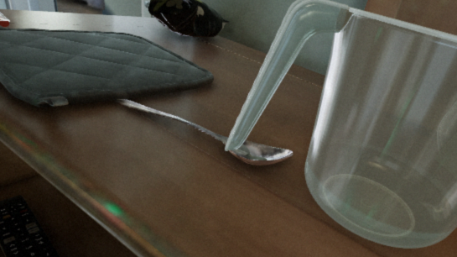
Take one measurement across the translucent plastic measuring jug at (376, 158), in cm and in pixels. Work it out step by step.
Actual size ≈ 11.2 cm
Opposite edges: (356, 234), (414, 24)
Size in the image = √((414 - 356)² + (234 - 24)²) = 218 px
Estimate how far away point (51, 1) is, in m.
1.246
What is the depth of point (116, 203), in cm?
16.7
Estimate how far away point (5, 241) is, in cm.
34.8
